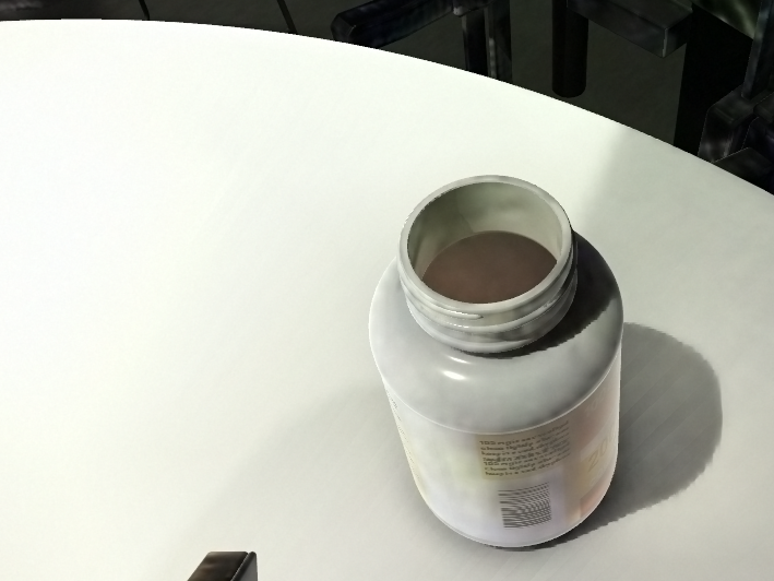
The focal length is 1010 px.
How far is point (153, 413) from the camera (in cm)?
29.4
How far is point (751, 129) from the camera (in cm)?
45.6
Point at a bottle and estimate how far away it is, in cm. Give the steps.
Position in the image: (515, 327)
Endpoints: (375, 360), (620, 360)
Size in pixels = 620 - 375 = 245 px
True size ≈ 5.2 cm
Depth = focal length · true size / size in pixels = 1010 · 5.2 / 245 = 21.4 cm
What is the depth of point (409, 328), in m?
0.213
